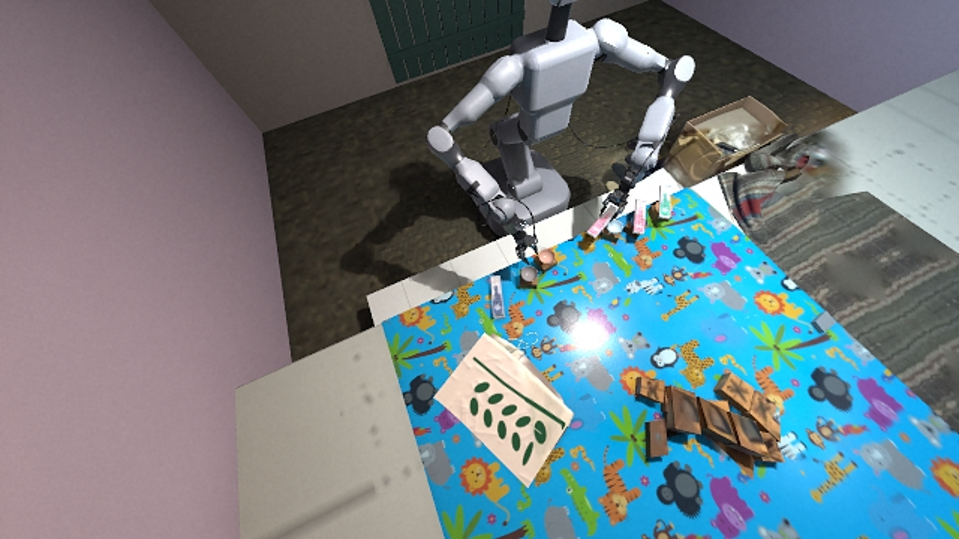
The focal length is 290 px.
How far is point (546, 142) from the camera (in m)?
2.479
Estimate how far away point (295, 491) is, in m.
1.124
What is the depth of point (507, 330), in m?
1.336
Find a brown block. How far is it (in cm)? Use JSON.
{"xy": [711, 427], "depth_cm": 102.8}
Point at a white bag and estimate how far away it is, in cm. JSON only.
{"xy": [538, 412], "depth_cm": 109.3}
